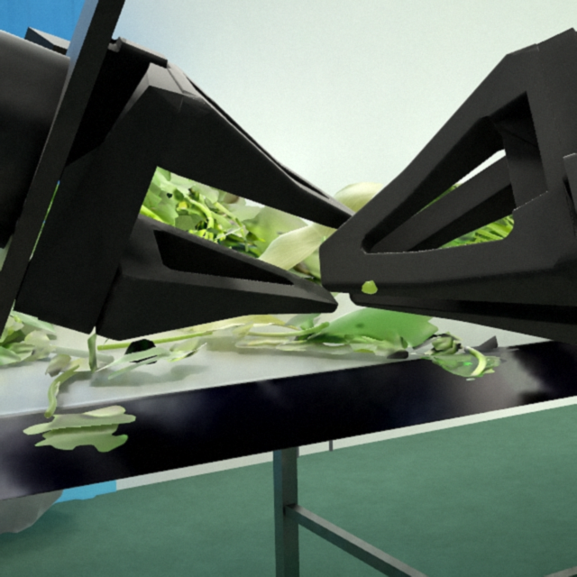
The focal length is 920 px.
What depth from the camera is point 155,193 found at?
81.2cm

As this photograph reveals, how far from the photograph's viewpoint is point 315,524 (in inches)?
71.29

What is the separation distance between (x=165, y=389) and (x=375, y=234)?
0.246 meters

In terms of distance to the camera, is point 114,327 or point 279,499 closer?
point 114,327

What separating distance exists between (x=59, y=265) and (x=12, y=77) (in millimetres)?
49

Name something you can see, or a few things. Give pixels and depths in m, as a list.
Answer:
- green sprig [404, 332]: 0.551 m

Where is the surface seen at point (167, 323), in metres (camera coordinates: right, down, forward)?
(-0.034, 0.010, 0.255)

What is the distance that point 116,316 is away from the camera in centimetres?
24.6

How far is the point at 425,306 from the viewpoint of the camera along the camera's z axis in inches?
10.22

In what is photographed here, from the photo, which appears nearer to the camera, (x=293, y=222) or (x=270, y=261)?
(x=270, y=261)

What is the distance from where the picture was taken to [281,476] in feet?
6.254

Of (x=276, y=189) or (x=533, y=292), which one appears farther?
(x=276, y=189)

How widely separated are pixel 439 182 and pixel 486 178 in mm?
27

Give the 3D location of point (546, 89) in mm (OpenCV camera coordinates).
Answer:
(63, -48, 223)

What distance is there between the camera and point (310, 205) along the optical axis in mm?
268

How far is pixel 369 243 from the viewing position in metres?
0.256

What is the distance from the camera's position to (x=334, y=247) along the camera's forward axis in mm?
259

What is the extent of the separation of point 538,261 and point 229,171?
0.283 feet
